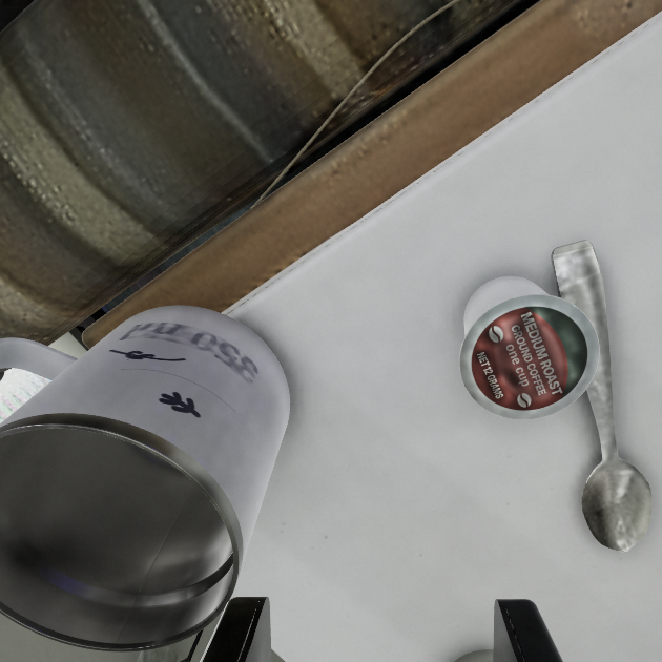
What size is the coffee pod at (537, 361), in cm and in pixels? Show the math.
Physical span ≈ 5.2 cm
Edges: (463, 321), (587, 388)
Span in pixels = √((587 − 463)² + (388 − 321)²) = 141 px
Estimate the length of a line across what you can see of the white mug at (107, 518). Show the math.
Physical span ≈ 10.0 cm
Edges: (75, 357), (134, 651)
Span in pixels = √((134 − 75)² + (651 − 357)²) = 300 px
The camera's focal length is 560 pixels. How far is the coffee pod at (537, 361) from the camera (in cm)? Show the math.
Distance from the camera = focal length × physical span ÷ span in pixels = 560 × 5.2 ÷ 141 = 20.7 cm
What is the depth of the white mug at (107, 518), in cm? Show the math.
Distance from the camera = focal length × physical span ÷ span in pixels = 560 × 10.0 ÷ 300 = 18.7 cm
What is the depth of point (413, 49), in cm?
25.4
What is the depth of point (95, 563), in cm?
20.7
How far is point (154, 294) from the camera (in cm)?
27.6
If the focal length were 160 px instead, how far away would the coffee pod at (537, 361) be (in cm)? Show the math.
Distance from the camera = focal length × physical span ÷ span in pixels = 160 × 5.2 ÷ 141 = 5.9 cm
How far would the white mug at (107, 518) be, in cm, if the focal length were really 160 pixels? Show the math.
Distance from the camera = focal length × physical span ÷ span in pixels = 160 × 10.0 ÷ 300 = 5.3 cm
